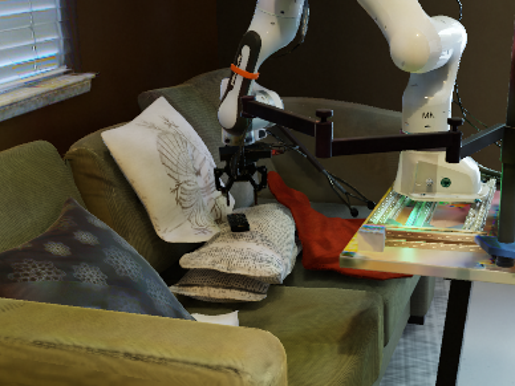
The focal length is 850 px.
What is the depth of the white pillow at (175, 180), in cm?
237.0
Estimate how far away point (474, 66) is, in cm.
357.1
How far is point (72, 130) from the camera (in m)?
2.75
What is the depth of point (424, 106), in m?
1.88
